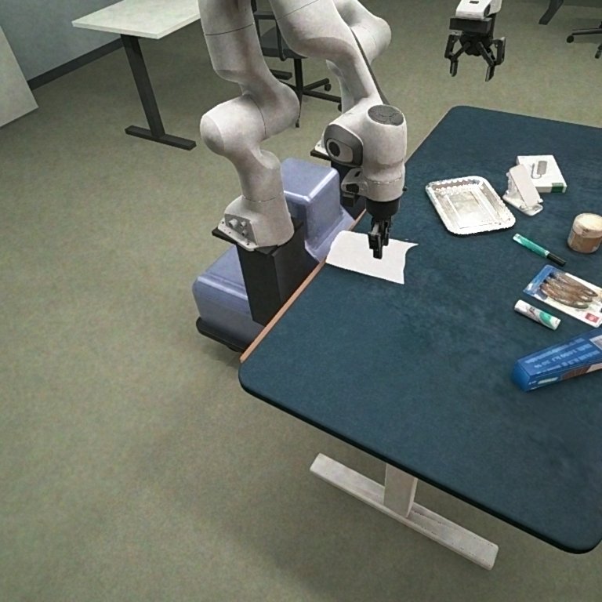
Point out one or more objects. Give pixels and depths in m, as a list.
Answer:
- blue cookie box (589, 346): 0.994 m
- silver tray (476, 208): 1.418 m
- white sheet (359, 252): 1.315 m
- white phone stand (524, 199): 1.364 m

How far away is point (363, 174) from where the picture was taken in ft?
3.44

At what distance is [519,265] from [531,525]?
0.65 metres

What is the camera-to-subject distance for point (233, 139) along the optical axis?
1.11 meters

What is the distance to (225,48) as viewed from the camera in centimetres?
103.0

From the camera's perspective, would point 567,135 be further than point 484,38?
Yes

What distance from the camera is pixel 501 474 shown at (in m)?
0.88

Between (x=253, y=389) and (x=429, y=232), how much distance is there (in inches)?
26.15

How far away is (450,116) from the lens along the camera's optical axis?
71.44 inches

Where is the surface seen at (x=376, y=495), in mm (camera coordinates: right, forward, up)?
(237, 1561, -611)

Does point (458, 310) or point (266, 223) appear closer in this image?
point (458, 310)

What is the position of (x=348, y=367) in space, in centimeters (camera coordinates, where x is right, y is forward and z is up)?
(10.2, 106.6, -14.2)

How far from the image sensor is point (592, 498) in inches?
32.95

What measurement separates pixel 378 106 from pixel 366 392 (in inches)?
22.32

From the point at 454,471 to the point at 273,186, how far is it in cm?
77.6

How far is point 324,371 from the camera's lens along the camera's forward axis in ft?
3.49

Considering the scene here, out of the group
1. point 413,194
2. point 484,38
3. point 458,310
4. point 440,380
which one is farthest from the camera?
point 413,194

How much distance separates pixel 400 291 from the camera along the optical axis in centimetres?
121.3
